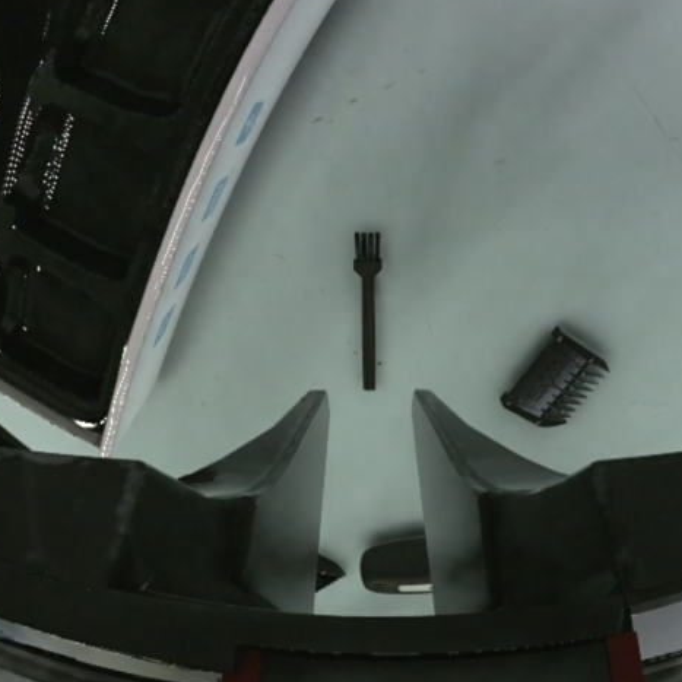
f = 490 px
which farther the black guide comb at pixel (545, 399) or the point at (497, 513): The black guide comb at pixel (545, 399)
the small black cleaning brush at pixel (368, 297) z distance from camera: 21 cm
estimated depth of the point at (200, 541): 5 cm
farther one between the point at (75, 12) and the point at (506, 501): The point at (75, 12)
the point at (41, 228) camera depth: 16 cm
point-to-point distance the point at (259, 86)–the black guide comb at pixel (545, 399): 19 cm
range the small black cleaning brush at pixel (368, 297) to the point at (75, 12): 18 cm
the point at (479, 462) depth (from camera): 9 cm
